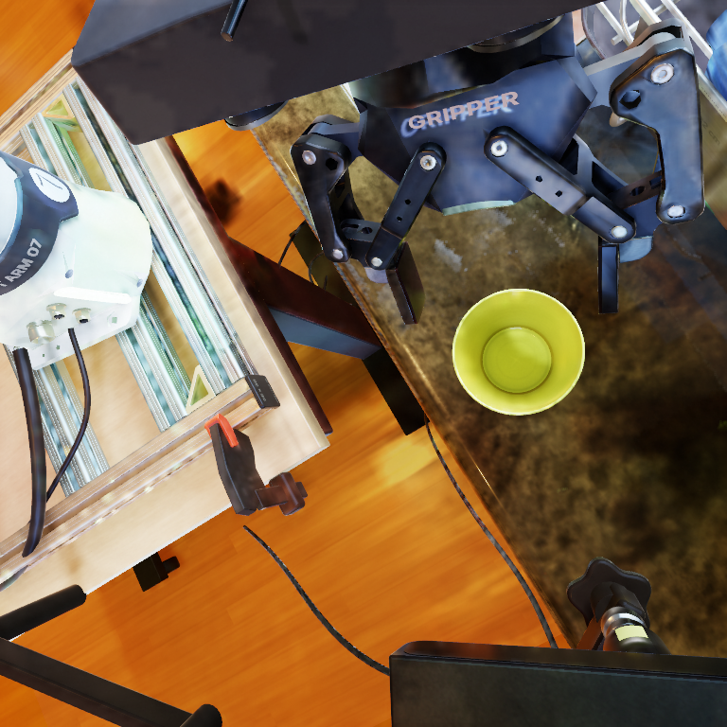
Query: The yellow green cup at pixel x=510, y=366: more than 50cm from the lens or not?
Result: No.
Query: Check if the spot at x=418, y=701 is closer to camera than the spot at x=505, y=74.
Result: No.
Query: How far back from the spot at x=434, y=59 is the spot at x=470, y=718 along the optical axis, in centimetres?
Result: 2.4
Query: Identify the one closer to the camera: the spot at x=79, y=101 or the spot at x=550, y=532.
Result: spot at x=550, y=532
Query: Any idea how far the yellow green cup at pixel x=510, y=366 is from the spot at x=79, y=101, in centimetres?
Result: 57.9
Query: Depth to the spot at x=508, y=398, please. In centimetres, please.
Result: 35.6
